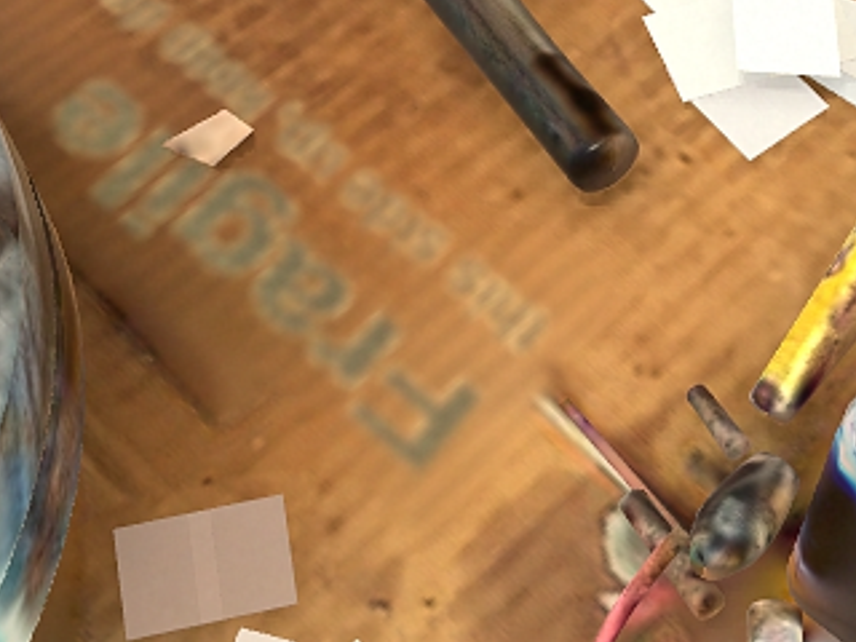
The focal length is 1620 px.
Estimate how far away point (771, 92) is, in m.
0.30
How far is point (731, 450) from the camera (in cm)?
25.0
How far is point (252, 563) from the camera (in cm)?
25.1
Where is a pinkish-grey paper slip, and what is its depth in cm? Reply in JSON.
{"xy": [212, 547], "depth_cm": 25.2}
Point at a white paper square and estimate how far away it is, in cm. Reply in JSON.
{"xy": [779, 22], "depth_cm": 29.7}
